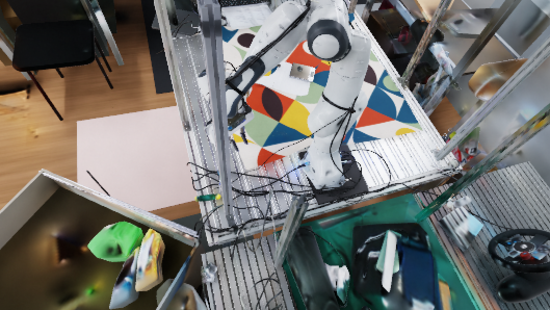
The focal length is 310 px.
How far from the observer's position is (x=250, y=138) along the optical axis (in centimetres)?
141.8

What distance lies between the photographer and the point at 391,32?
2.332 metres

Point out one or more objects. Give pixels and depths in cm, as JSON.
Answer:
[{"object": "navy cloth", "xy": [404, 286], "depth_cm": 115.3}, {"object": "steering wheel", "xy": [521, 261], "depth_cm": 108.0}, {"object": "keyboard", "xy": [244, 3], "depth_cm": 191.0}]

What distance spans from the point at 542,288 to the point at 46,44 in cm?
284.0

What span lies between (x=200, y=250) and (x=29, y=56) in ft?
5.458

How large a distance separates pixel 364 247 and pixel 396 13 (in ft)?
6.772

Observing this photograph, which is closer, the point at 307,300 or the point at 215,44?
the point at 215,44

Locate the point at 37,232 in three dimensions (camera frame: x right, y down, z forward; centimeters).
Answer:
(-95.2, 31.7, 132.7)

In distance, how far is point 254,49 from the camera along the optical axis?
0.906 metres

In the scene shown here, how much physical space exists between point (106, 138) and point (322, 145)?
1681 millimetres

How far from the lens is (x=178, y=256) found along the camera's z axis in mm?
1309

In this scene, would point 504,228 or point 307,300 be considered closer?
point 307,300

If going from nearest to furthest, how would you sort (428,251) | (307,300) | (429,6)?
1. (307,300)
2. (428,251)
3. (429,6)

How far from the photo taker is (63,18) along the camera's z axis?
85.21 inches

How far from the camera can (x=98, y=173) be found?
2090 mm

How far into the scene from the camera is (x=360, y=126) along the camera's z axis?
151.5 centimetres

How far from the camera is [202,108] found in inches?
59.03

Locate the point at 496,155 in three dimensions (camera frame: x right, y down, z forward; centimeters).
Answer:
(62.8, 0.2, 84.4)
